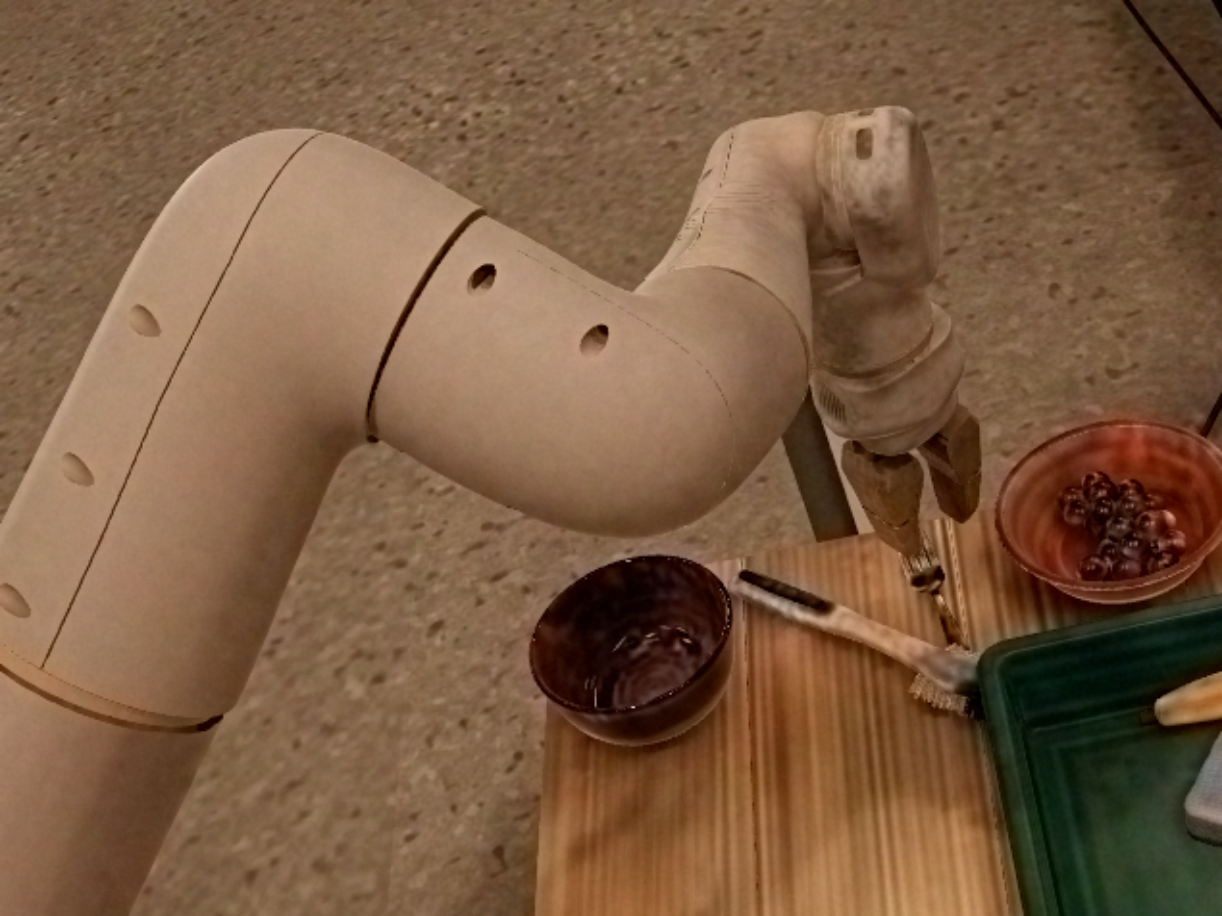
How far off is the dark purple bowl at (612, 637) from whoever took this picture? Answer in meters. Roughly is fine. around 1.4 meters
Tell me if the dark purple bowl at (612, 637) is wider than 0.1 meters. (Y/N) Y
